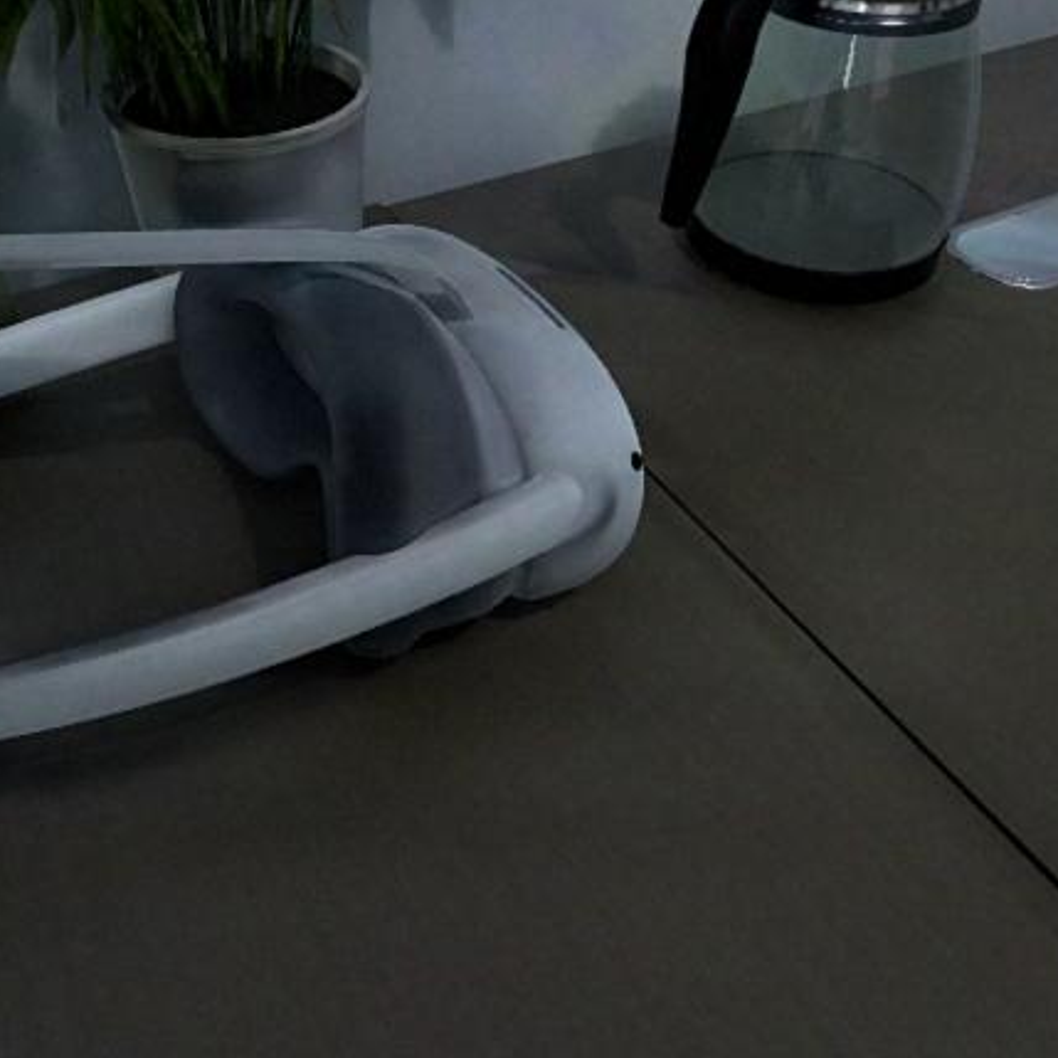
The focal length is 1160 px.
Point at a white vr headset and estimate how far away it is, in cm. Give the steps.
Position in the image: (353, 390)
Edge pixels: (94, 232), (201, 687)
Apparent size = √((201 − 94)² + (687 − 232)²) = 467 px
Real size ≈ 14.3 cm
Depth = focal length × real size / apparent size = 1160 × 14.3 / 467 = 35.5 cm
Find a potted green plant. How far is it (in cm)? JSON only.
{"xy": [302, 149], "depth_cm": 46.8}
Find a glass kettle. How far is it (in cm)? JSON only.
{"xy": [874, 65], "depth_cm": 50.1}
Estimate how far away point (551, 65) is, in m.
0.660
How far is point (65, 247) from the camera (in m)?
0.357
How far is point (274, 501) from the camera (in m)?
0.458
